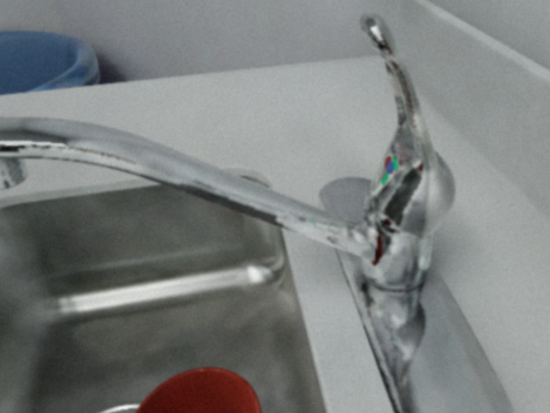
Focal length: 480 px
[request] the point at 181,80 further from lens than the faucet lever handle located at 406,184
Yes or no?
[reply] yes
[request] What's the depth of the point at 348,110 in this frame?
[reply] In camera coordinates, the point at 348,110 has a depth of 546 millimetres.
[request] Give the range difference of the point at 20,24 relative to the point at 421,205.
[reply] Depth-wise, the point at 20,24 exceeds the point at 421,205 by 926 millimetres.
